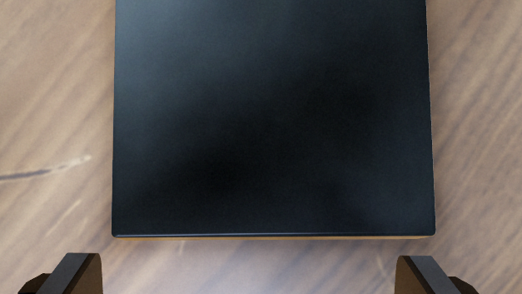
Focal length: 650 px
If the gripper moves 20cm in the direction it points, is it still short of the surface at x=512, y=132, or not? No
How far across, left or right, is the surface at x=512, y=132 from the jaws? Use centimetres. right 10.4
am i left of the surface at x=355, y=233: Yes
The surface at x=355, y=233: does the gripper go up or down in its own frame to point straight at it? down
